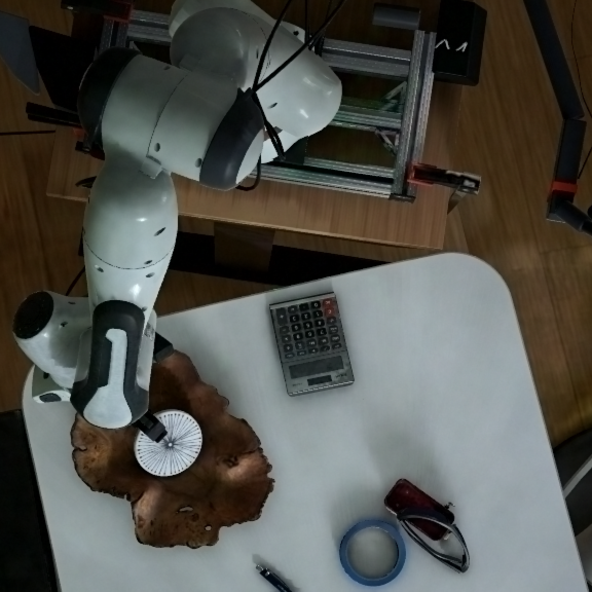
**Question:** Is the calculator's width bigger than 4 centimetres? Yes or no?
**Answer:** yes

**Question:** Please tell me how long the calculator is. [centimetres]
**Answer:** around 15 centimetres

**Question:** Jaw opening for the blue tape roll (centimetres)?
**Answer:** around 10 centimetres

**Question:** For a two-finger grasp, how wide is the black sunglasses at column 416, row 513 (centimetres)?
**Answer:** around 6 centimetres

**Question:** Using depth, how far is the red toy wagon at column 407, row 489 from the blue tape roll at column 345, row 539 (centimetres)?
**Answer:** around 12 centimetres

